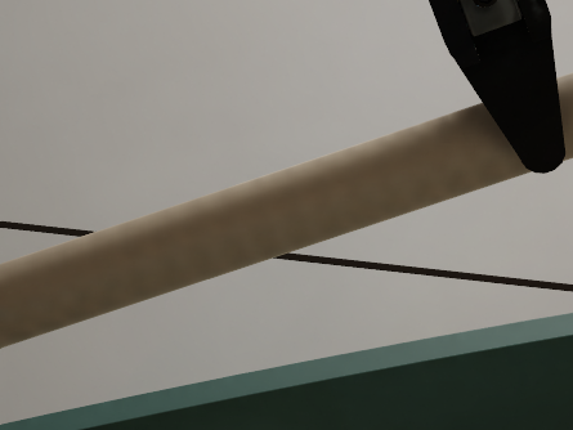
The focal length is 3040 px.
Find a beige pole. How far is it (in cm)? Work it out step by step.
Location: (413, 156)
Endpoints: (240, 183), (265, 260)
Size in the image = √((265 - 240)² + (260 - 183)²) = 81 px
Physical size ≈ 1.6 cm
Distance = focal length · physical size / size in the image = 3040 · 1.6 / 81 = 60.0 cm
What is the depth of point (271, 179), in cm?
58.8
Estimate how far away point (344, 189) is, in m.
0.58
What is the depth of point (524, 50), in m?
0.57
